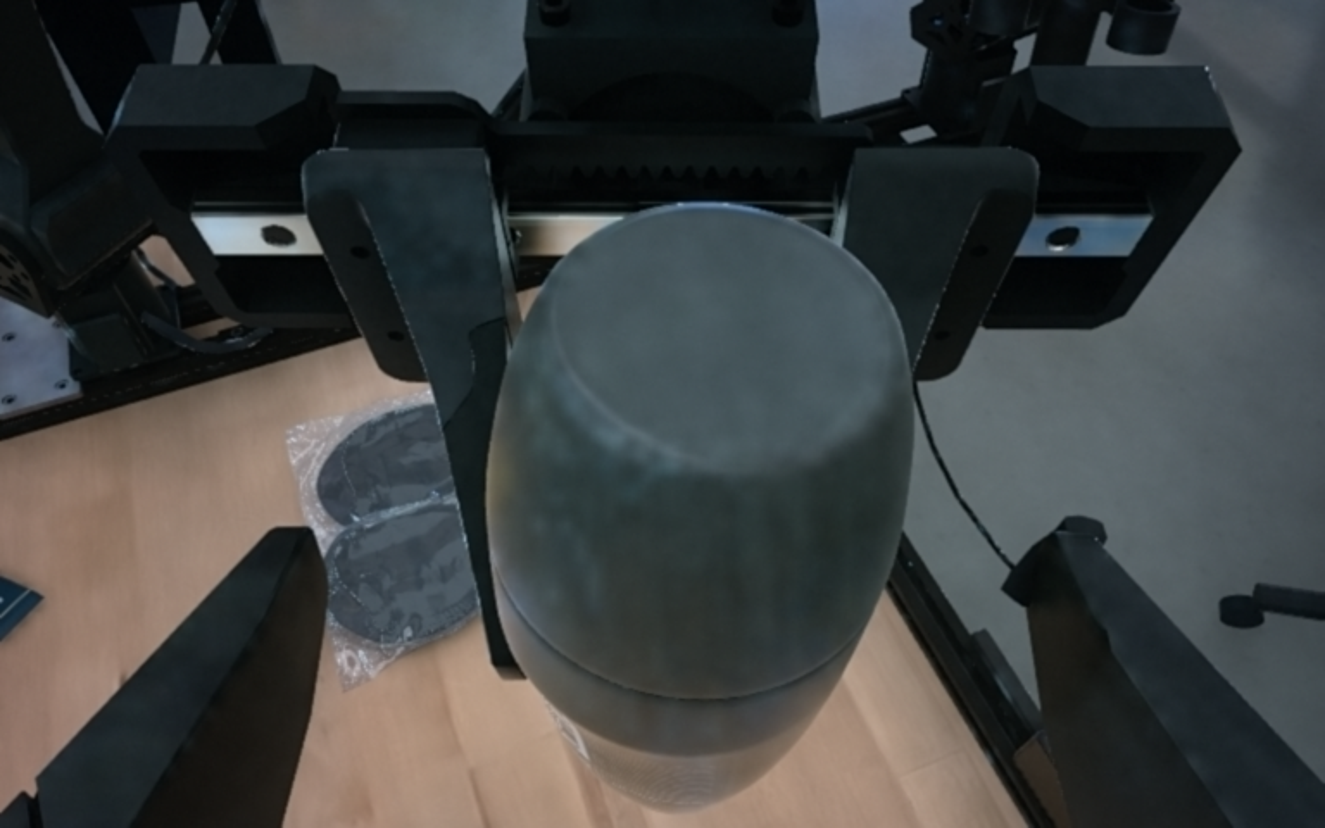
**I'm about to grab the grey toiletry bottle. How wide is it? Spell it out.**
four centimetres

**Depth to the grey toiletry bottle, please. Spell it out.**
seven centimetres

